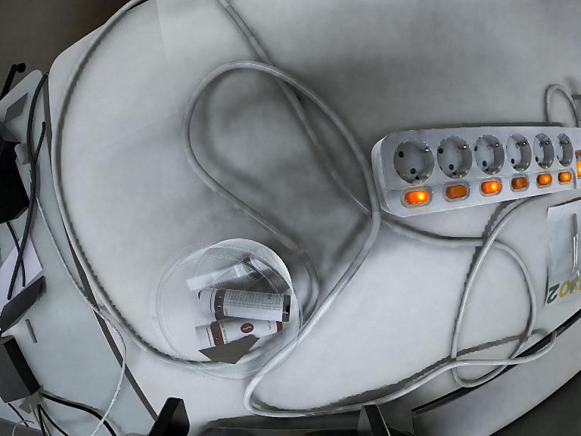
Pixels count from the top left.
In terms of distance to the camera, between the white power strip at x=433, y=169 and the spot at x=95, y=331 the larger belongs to the spot at x=95, y=331.
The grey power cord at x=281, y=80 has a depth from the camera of 248 millimeters.
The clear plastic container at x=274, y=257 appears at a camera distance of 242 millimeters.
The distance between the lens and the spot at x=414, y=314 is 278 millimeters.
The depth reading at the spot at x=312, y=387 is 288 millimeters.
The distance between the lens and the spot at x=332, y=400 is 290 millimeters.
